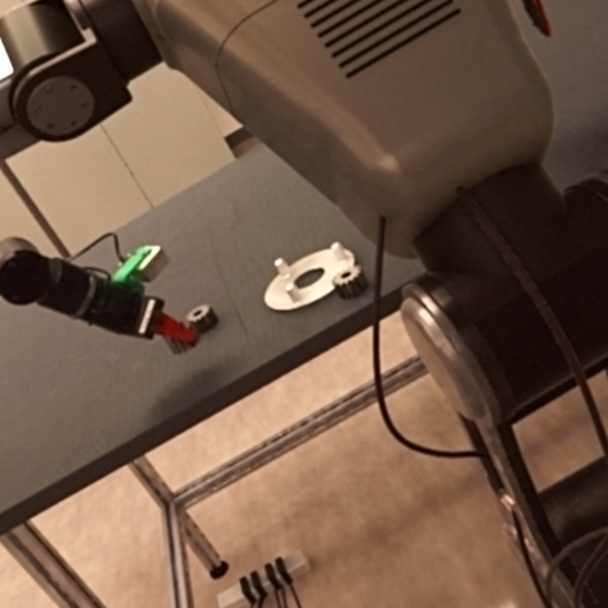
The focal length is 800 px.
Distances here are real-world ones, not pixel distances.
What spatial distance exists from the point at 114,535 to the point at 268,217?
142.6 centimetres

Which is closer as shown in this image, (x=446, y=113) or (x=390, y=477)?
(x=446, y=113)

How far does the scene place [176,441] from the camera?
269.5 centimetres

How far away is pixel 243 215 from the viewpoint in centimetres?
148.0

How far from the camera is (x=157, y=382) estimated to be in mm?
1093

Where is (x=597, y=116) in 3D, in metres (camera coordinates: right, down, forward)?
(0.402, -0.258, 1.137)

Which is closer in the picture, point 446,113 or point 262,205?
point 446,113

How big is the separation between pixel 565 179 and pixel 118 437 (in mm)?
656

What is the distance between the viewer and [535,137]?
0.570 meters

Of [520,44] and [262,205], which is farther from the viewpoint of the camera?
[262,205]

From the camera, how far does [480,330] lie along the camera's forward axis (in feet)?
1.847

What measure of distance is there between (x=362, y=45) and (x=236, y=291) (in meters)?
0.675

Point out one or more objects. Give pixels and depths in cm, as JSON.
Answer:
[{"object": "silver round plate", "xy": [280, 300], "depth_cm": 110.6}]

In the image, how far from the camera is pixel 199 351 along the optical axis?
1.110 metres

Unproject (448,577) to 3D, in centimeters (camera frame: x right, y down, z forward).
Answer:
(30.9, 59.0, 175.4)

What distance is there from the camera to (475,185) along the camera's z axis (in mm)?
575

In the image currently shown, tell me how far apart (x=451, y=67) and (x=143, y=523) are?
6.893 feet

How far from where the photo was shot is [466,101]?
0.559m
